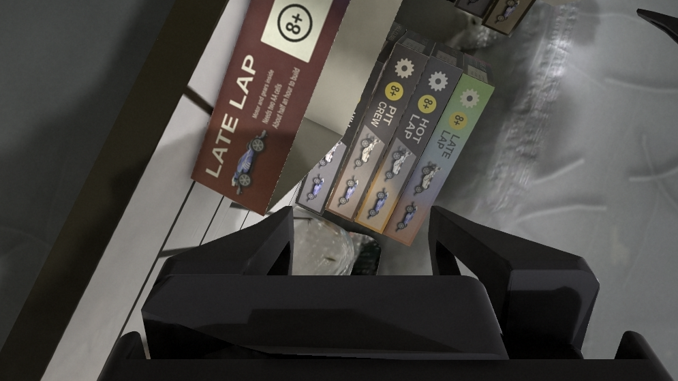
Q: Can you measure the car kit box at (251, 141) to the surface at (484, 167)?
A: The real-world distance between the car kit box at (251, 141) and the surface at (484, 167) is approximately 610 mm.
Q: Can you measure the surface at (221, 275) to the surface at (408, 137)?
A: The real-world distance between the surface at (221, 275) and the surface at (408, 137) is approximately 512 mm.
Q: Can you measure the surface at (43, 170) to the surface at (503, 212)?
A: The real-world distance between the surface at (43, 170) and the surface at (503, 212) is approximately 771 mm.
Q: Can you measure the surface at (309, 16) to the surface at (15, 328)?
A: The real-world distance between the surface at (309, 16) and the surface at (15, 328) is approximately 167 mm.
